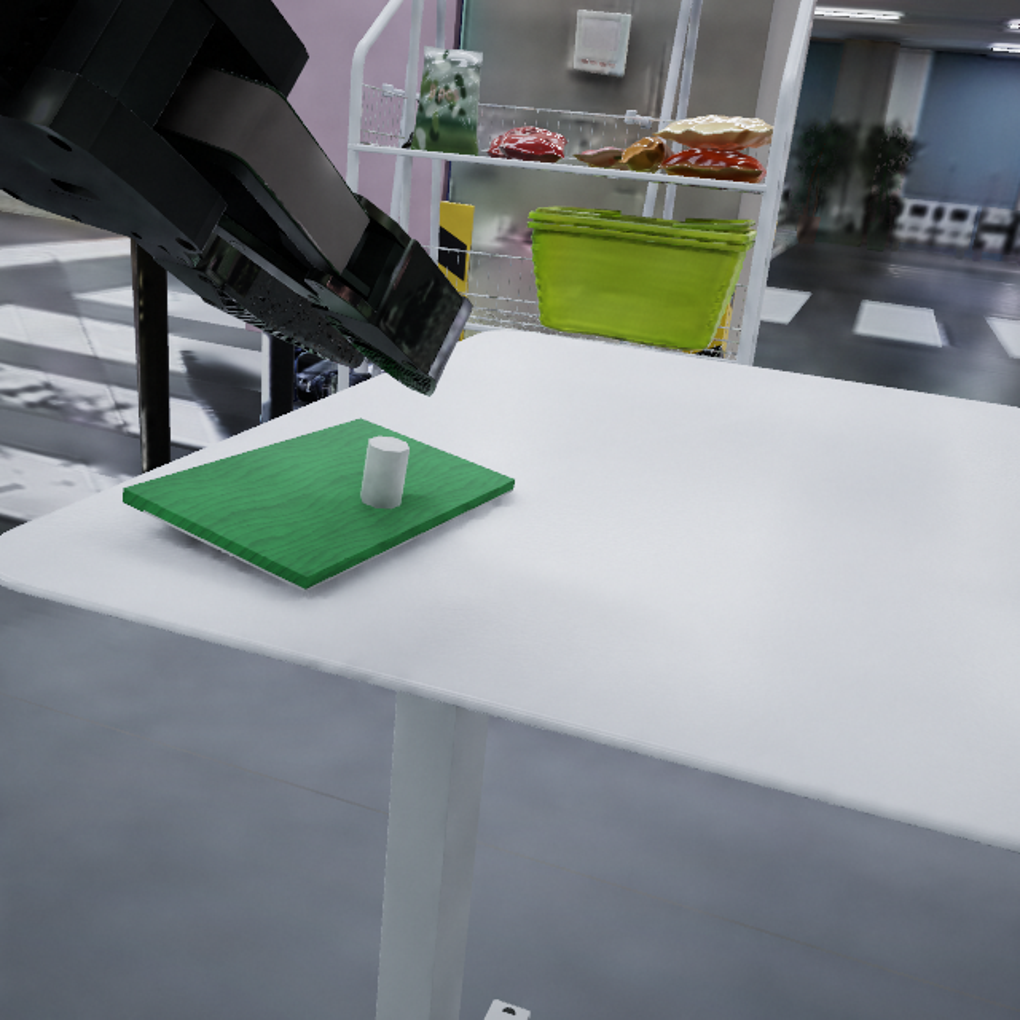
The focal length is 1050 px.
So how far is the wire cart at (765, 236) from the lid at (329, 478)? Report lengths in m.
1.30 metres

What is the width of the green basket at (623, 290)? Report lengths in m.
0.33 metres

Depth to the rack at (695, 21), please. Report lengths in m.
2.04 metres

